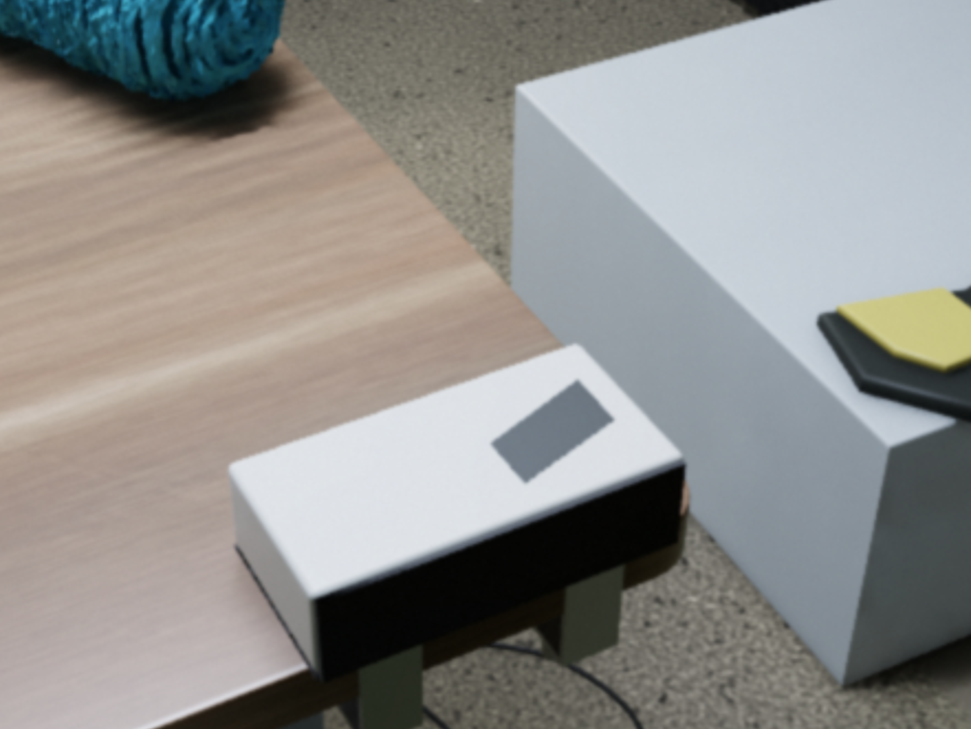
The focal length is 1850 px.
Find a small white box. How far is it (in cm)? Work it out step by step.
Position in the image: (516, 507)
Edges: (255, 582), (655, 425)
Size in the image = √((655 − 255)² + (582 − 425)²) = 430 px
Real size ≈ 14.9 cm
Distance = focal length × real size / size in the image = 1850 × 14.9 / 430 = 64.1 cm
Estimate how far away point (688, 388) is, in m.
1.80
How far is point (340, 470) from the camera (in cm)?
63.2
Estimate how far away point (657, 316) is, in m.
1.81
